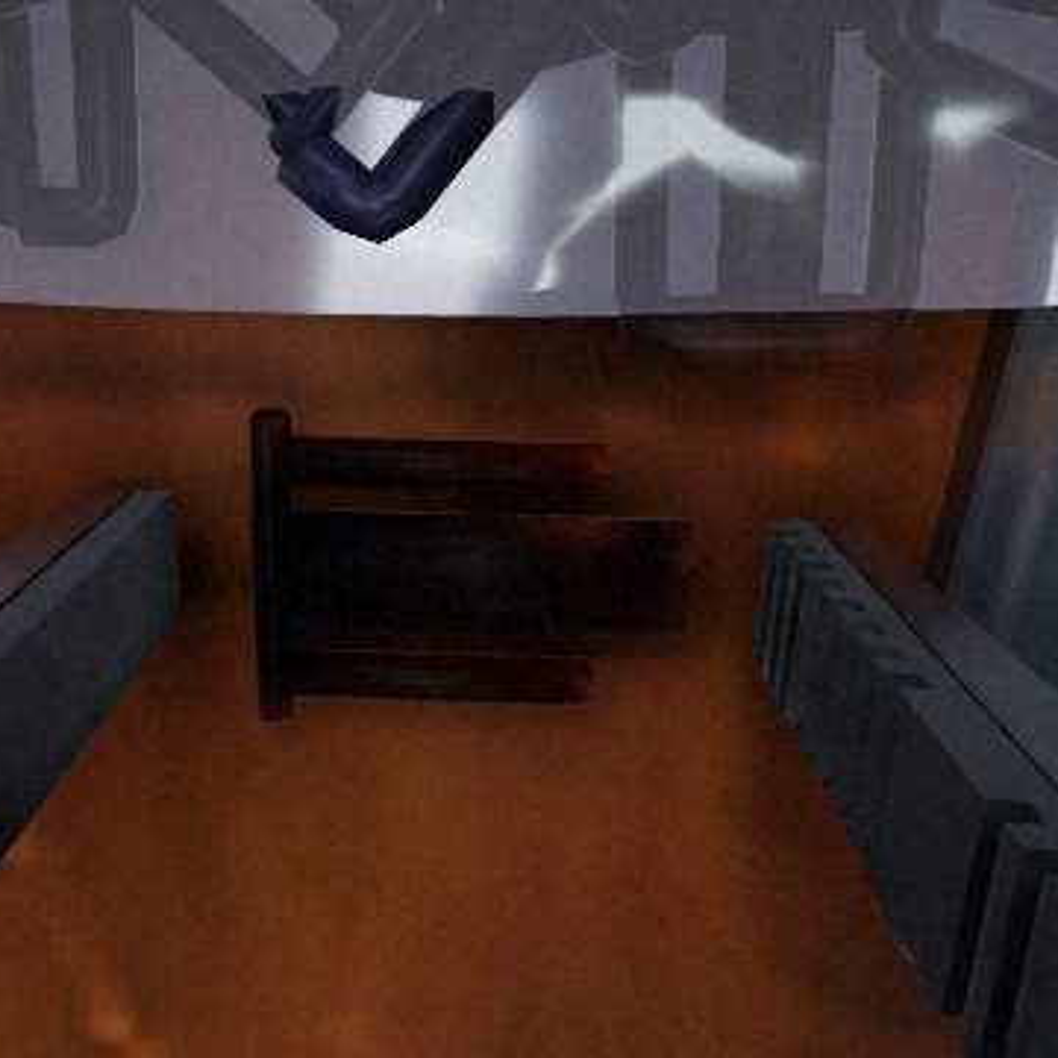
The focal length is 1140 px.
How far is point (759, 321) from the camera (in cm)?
8.9
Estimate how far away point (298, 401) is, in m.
0.101
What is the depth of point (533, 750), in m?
0.108
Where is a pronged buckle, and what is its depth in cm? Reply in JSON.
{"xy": [345, 553], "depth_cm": 9.9}
